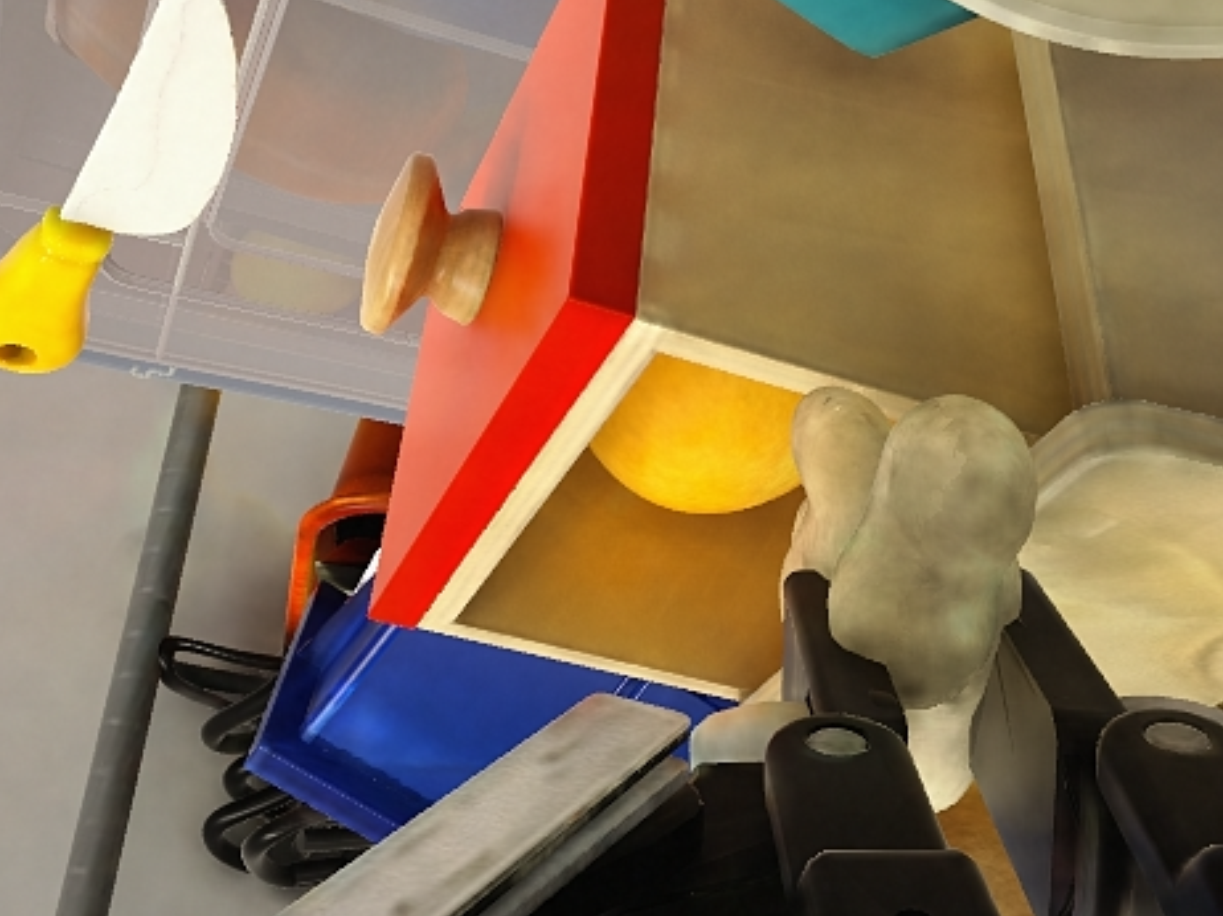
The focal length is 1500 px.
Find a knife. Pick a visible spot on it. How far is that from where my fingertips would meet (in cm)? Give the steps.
Where the fingertips would meet: at (904, 659), depth ≈ 16.8 cm
Knife: at (173, 146), depth ≈ 30.6 cm
Ahead = object depth − fingertip depth = 30.6 − 16.8 = 13.8 cm
Right of the fingertips ≈ -12.4 cm
Down from the fingertips ≈ -7.3 cm
Total distance = √(ahead² + right² + down²) = √(13.8² + (-12.4)² + (-7.3)²) = 19.9 cm
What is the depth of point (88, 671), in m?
0.879
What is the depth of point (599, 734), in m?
0.115
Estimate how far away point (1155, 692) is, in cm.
25.4
